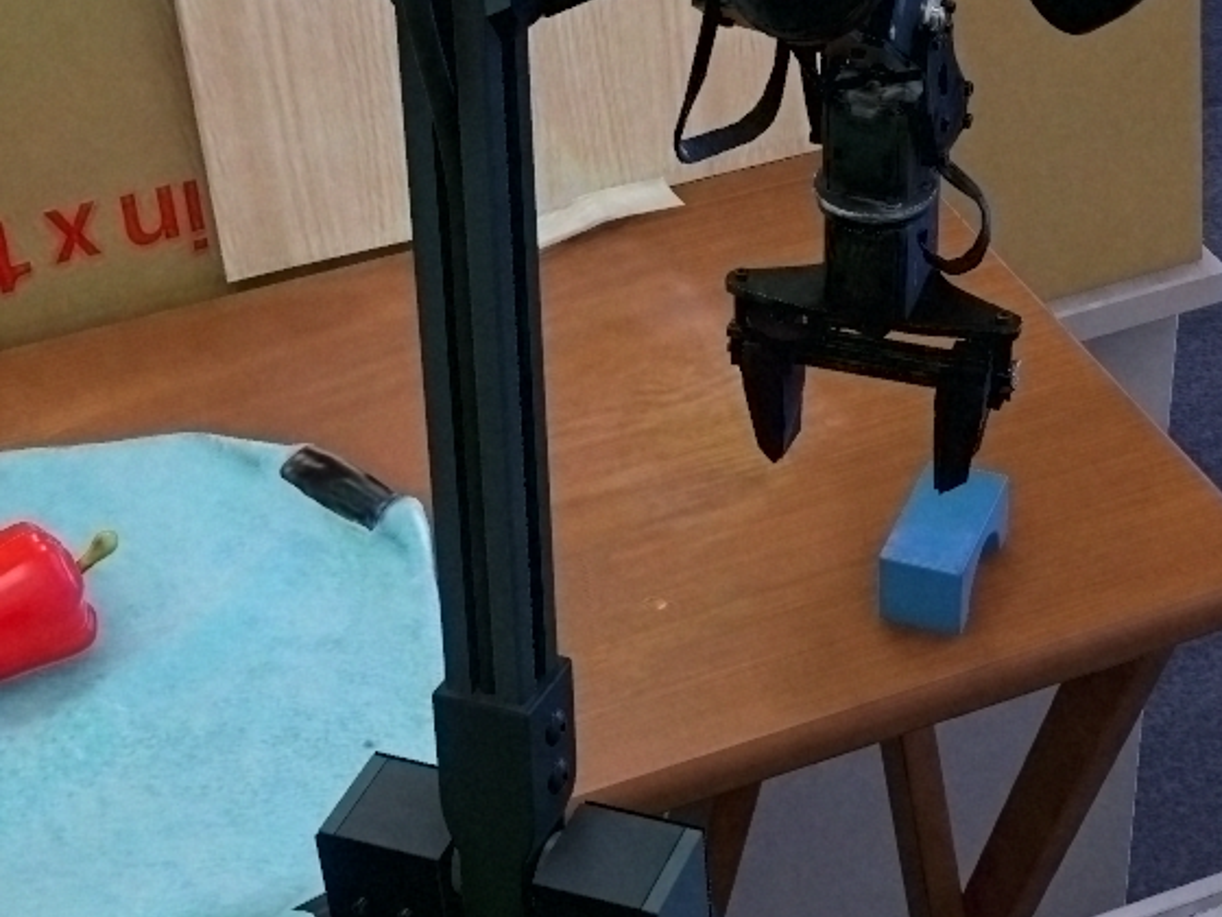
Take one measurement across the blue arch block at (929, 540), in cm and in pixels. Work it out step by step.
Actual span ≈ 3.2 cm
Edge pixels: (895, 524), (977, 563)
Apparent span = √((977 - 895)² + (563 - 524)²) = 91 px
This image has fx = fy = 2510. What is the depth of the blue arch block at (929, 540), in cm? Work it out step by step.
Distance = focal length × actual span / apparent span = 2510 × 3.2 / 91 = 88.3 cm
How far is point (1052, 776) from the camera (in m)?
1.073
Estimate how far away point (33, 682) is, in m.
0.861
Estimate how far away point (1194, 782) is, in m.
1.804
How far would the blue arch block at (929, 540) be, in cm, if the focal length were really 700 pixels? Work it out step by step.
Distance = focal length × actual span / apparent span = 700 × 3.2 / 91 = 24.6 cm
